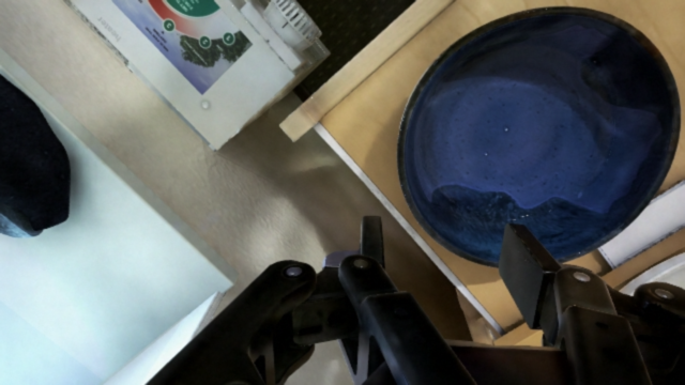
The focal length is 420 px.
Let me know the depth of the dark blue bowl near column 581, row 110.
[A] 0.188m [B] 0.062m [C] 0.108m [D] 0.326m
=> D
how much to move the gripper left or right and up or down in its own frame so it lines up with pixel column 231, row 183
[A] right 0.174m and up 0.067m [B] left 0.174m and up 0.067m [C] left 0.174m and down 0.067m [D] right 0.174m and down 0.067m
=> C
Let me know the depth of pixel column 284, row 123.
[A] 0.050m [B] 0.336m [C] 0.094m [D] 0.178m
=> B
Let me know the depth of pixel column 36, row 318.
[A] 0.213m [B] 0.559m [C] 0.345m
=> C
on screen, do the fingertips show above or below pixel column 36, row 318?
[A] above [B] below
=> A
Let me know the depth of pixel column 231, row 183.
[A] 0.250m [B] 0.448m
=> B
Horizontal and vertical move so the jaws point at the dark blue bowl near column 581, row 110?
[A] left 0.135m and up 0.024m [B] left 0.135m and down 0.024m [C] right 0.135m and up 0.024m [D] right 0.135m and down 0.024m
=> C
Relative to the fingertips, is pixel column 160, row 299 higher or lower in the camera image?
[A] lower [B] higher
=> A
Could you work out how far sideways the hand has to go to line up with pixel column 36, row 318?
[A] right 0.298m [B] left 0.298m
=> B
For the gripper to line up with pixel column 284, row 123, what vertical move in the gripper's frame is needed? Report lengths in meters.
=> up 0.013m
